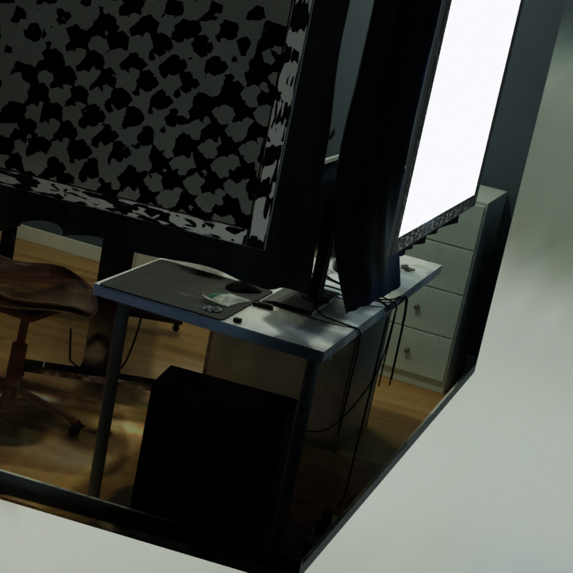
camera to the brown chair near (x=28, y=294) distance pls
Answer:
It's 4.54 meters away.
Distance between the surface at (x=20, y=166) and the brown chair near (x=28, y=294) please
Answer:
About 0.83 meters apart.
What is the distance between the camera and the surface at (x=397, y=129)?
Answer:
It's 4.06 meters away.
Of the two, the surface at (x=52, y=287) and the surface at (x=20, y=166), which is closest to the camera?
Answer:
The surface at (x=20, y=166), by the look of it.
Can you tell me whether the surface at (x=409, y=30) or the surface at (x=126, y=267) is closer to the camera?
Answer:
The surface at (x=409, y=30) is nearer the lens.
